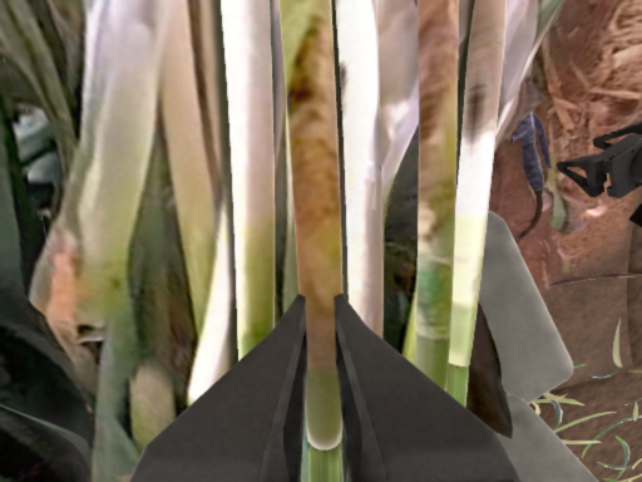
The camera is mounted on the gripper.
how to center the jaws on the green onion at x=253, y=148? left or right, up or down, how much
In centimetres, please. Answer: left by 2.7 cm / up by 5.7 cm
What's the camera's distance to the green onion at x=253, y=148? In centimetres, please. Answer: 11.6 cm
